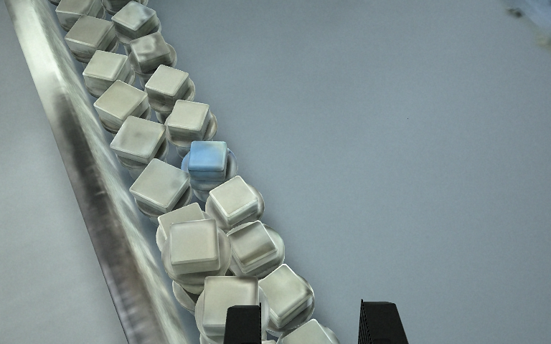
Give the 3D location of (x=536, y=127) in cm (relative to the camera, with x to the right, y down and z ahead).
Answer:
(13.5, -2.3, 33.6)

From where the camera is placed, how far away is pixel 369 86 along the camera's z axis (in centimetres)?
35.5

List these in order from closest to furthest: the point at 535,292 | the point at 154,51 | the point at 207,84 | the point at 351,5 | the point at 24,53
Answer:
the point at 535,292, the point at 24,53, the point at 154,51, the point at 207,84, the point at 351,5

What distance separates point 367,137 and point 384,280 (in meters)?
0.080

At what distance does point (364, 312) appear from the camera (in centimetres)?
16.1

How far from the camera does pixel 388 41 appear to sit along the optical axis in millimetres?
372

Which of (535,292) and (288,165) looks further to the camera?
(288,165)

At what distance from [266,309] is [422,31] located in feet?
0.696

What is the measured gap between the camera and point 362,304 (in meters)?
0.164

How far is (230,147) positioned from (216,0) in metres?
0.112

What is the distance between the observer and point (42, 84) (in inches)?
11.95

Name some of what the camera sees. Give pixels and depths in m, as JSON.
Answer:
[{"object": "plastic plug", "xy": [153, 190], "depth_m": 0.288}]

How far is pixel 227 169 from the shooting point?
0.996ft

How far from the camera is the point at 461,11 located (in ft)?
1.257

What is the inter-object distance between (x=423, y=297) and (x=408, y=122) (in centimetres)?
9.7

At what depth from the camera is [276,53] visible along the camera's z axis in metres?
0.371

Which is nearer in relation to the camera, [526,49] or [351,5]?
[526,49]

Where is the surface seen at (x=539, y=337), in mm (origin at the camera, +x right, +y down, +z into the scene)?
(113, 71, 276)
